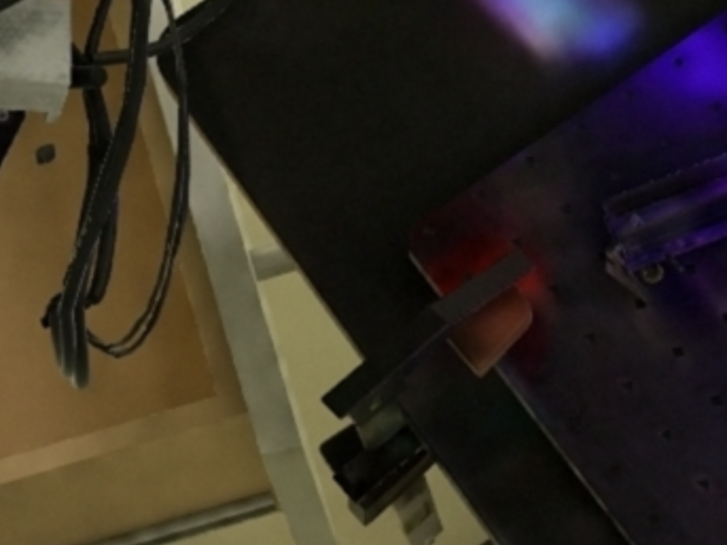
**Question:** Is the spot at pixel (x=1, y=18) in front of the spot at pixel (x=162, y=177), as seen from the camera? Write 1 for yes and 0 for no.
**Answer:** 1

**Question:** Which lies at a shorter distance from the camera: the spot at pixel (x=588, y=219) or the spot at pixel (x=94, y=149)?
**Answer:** The spot at pixel (x=94, y=149) is closer.

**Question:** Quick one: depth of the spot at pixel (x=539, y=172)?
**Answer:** Roughly 1.68 meters from the viewpoint.

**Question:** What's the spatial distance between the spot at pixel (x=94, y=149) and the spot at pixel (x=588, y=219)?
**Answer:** Best guess: 0.34 meters.

